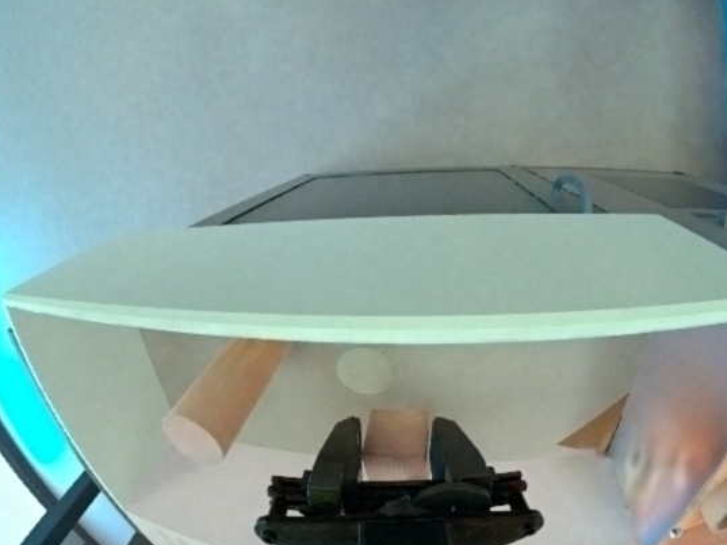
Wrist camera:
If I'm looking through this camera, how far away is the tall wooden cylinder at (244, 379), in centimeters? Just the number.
15.2
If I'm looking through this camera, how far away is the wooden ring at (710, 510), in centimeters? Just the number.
9.2
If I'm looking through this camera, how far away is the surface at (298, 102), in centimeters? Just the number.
57.8
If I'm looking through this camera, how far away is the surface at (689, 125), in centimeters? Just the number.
45.2
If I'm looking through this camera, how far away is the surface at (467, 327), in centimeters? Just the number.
8.5
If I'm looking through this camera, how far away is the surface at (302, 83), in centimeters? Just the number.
56.4
